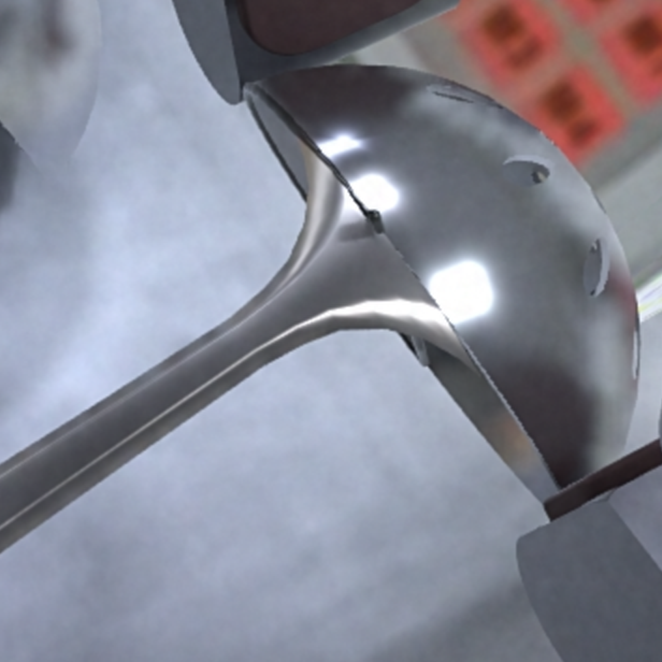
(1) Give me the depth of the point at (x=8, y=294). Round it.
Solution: 15 in or so.
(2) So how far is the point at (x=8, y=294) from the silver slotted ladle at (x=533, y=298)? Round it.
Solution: That's roughly 6 in.
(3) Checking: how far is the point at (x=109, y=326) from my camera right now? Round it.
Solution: The camera is 15 in from the point at (x=109, y=326).
